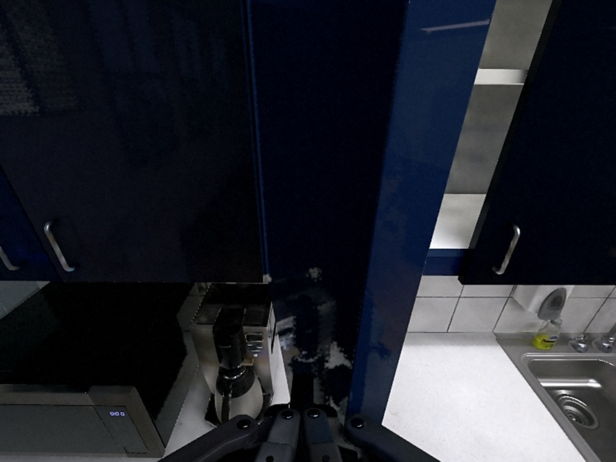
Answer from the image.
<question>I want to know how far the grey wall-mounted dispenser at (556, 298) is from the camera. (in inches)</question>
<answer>I'd say 37.6 in.</answer>
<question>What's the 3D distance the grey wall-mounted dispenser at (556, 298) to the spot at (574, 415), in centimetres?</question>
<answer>About 52.0 cm.</answer>
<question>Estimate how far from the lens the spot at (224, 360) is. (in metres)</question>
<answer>About 0.752 m.</answer>
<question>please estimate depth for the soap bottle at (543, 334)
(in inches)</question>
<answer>Depth: 42.6 in.</answer>
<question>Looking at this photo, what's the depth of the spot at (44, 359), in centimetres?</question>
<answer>68.6 cm or so.</answer>
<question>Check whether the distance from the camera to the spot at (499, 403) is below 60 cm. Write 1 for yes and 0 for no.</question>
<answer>0</answer>
